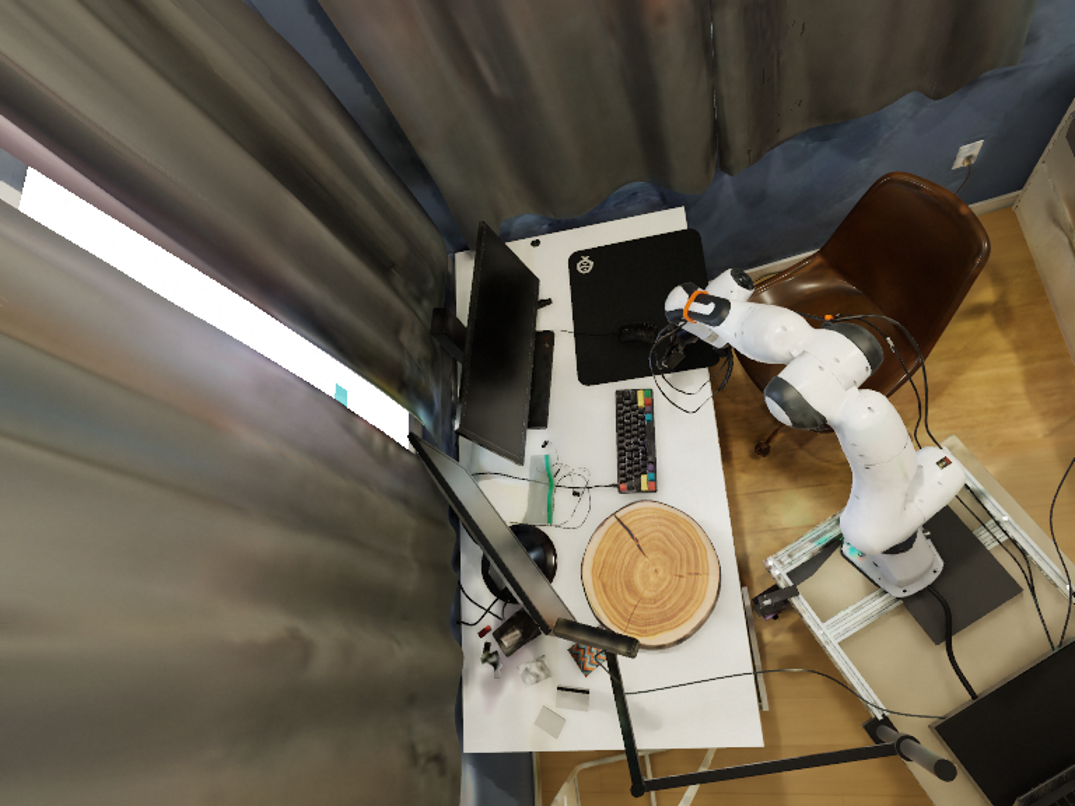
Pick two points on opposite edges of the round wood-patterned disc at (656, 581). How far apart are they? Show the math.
Physical size ~ 35.1 cm
Edges: (599, 524), (701, 626)
Apparent size = sqrt((701 - 599)**2 + (626 - 524)**2) = 144 px
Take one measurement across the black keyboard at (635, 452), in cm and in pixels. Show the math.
Physical size ~ 29.3 cm
Edges: (634, 389), (637, 493)
Apparent size = sqrt((637 - 634)**2 + (493 - 389)**2) = 104 px
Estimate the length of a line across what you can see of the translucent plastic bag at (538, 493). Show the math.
Physical size ~ 19.3 cm
Edges: (538, 523), (540, 455)
Apparent size = sqrt((540 - 538)**2 + (523 - 455)**2) = 68 px
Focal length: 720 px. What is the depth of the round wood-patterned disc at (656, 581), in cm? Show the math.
Depth = focal length * physical size / apparent size = 720 * 35.1 / 144 = 175.5 cm
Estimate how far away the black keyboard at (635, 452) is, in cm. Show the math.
Depth = focal length * physical size / apparent size = 720 * 29.3 / 104 = 202.8 cm
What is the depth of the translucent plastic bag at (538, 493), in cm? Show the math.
Depth = focal length * physical size / apparent size = 720 * 19.3 / 68 = 204.4 cm
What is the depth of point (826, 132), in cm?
213.2
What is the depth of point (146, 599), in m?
0.915
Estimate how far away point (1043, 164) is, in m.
2.364
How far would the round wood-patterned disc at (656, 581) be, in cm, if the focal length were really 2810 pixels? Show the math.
Depth = focal length * physical size / apparent size = 2810 * 35.1 / 144 = 684.9 cm
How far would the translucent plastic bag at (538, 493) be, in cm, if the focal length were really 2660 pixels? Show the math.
Depth = focal length * physical size / apparent size = 2660 * 19.3 / 68 = 755.0 cm
